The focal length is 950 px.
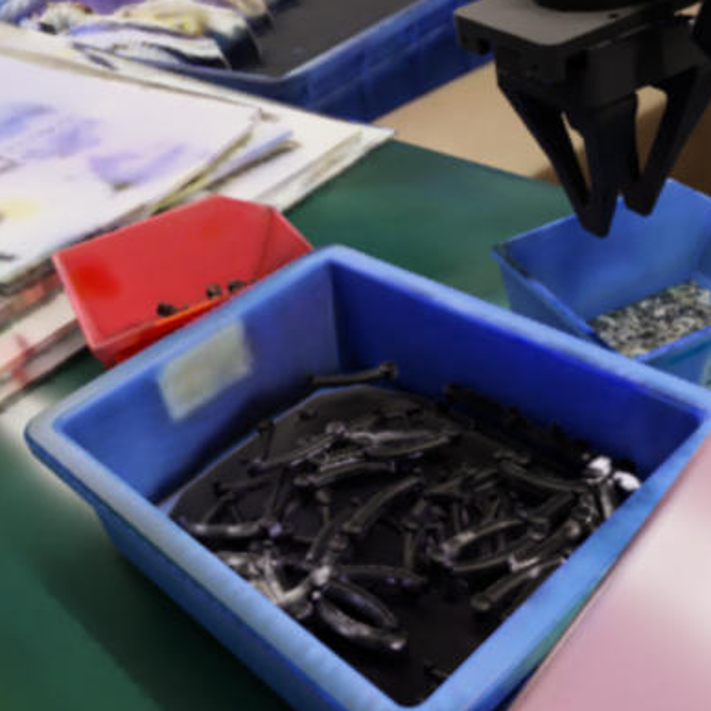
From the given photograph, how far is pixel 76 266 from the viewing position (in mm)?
567

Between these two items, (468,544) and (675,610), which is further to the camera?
(468,544)

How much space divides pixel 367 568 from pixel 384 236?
31.2 cm

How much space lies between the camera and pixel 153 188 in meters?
0.68

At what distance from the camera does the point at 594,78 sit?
0.34 meters

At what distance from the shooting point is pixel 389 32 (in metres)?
1.04

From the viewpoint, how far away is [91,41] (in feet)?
3.92

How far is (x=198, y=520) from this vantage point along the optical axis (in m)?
0.43

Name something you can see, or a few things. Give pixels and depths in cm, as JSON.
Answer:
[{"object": "black lever", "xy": [411, 584], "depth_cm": 35.0}]

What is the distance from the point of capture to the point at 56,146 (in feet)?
2.53

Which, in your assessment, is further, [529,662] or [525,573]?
[525,573]

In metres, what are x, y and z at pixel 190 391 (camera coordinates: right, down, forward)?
(-0.076, 0.017, 0.450)

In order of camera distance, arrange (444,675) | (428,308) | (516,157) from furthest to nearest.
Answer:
1. (516,157)
2. (428,308)
3. (444,675)

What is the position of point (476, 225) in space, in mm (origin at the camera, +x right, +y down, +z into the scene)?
(78, -83, 617)

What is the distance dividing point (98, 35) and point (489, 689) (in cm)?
109.2

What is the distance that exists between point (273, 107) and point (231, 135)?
3.98 inches

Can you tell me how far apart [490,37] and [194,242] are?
27.9cm

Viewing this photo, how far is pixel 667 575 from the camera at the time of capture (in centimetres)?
22.4
